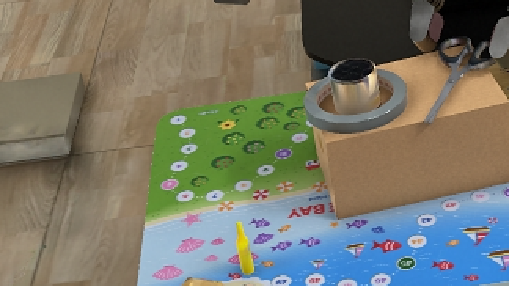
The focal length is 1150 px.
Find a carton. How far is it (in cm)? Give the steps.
Location: (374, 181)
Edge pixels: (316, 151), (508, 109)
Apparent size = √((508 − 316)² + (151 − 109)²) = 197 px
Physical size ≈ 22.3 cm
Depth = focal length × physical size / apparent size = 1150 × 22.3 / 197 = 130.2 cm
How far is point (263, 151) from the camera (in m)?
1.387
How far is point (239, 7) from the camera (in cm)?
234.3
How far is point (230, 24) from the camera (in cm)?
228.3
